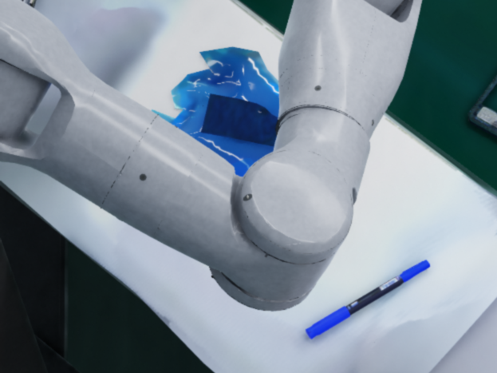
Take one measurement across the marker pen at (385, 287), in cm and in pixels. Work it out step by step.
Physical size ≈ 9.3 cm
Opposite edges: (348, 310), (429, 262)
Size in pixels = √((429 − 348)² + (310 − 262)²) = 94 px
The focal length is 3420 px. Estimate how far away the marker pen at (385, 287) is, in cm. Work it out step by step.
Distance = focal length × physical size / size in pixels = 3420 × 9.3 / 94 = 338.4 cm
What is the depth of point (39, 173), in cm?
339.9
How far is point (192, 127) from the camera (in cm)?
340.3
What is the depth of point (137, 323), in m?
4.151
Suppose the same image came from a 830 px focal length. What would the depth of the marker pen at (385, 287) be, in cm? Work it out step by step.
Distance = focal length × physical size / size in pixels = 830 × 9.3 / 94 = 82.1 cm
